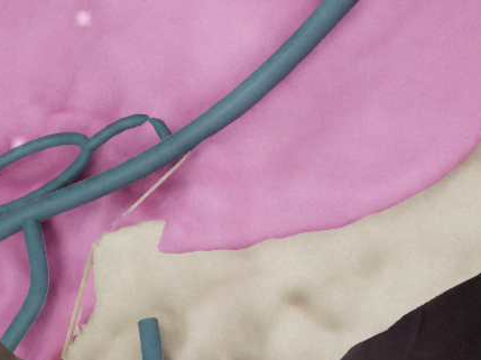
1. Robot, is the teal plastic clothes hanger near (187,137) under 36 centimetres from your finger tips?
Options: Yes | No
Yes
2. Where does pixel (136,250) sit laterally compared with the fingertips?
0.7 centimetres left
3. From the wrist camera view, how far is pixel (121,212) from the fingertips?
Options: 14.4 centimetres | 7.1 centimetres | 29.2 centimetres
14.4 centimetres
4. I'd like the distance from the camera to pixel (136,250).
Options: 50.3 centimetres | 23.8 centimetres
23.8 centimetres
